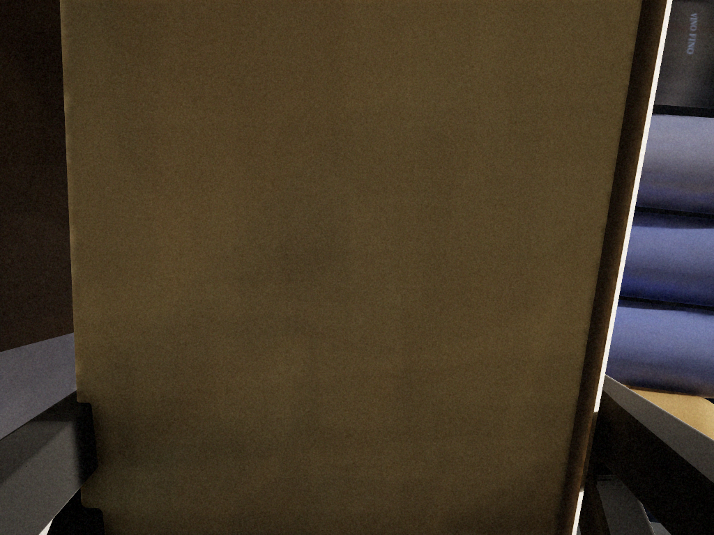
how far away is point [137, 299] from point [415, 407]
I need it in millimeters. 39 millimeters
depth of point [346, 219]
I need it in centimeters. 9.0 centimeters
